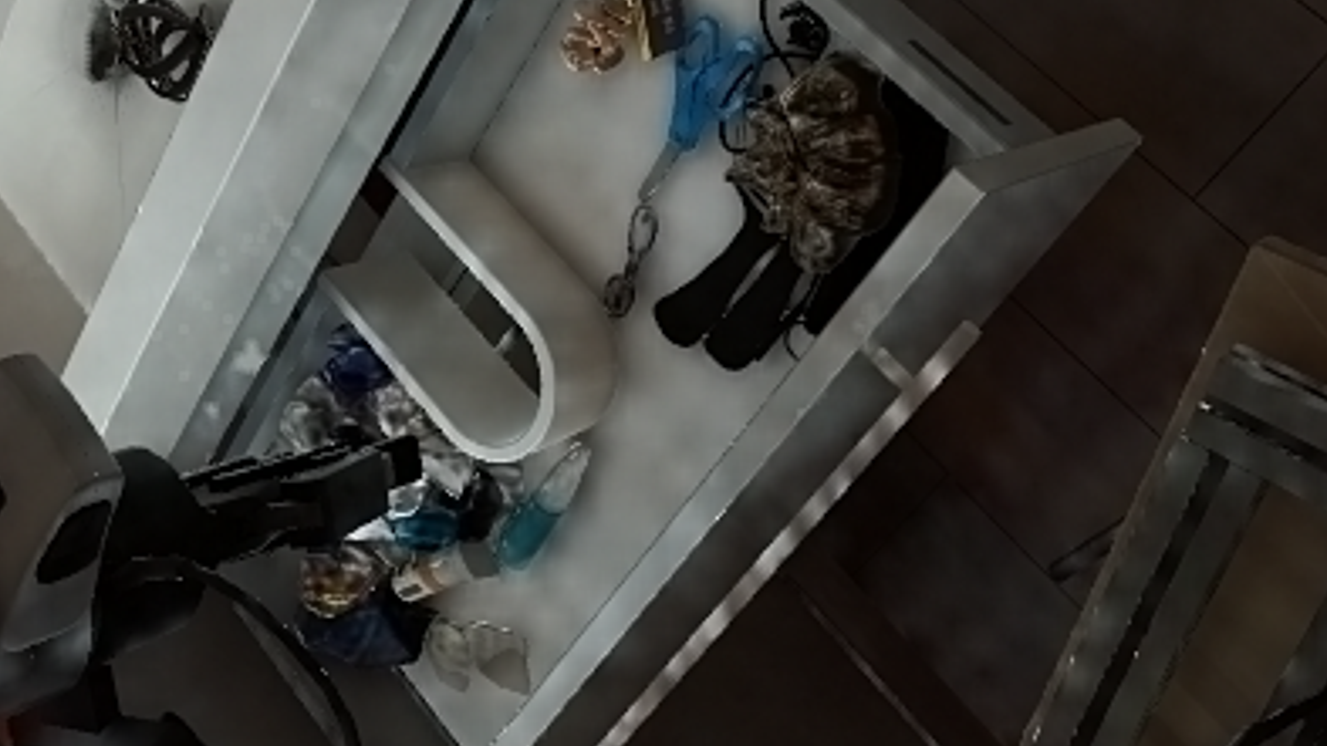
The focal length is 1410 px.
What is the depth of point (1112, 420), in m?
1.40
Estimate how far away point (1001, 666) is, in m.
1.50
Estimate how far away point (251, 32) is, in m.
0.74
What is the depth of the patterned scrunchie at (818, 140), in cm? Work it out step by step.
Real size ≈ 9.0 cm
Edge pixels: (780, 100), (884, 223)
Size in the image = √((884 − 780)² + (223 − 100)²) = 161 px
Depth = focal length × real size ÷ size in the image = 1410 × 9.0 ÷ 161 = 78.8 cm
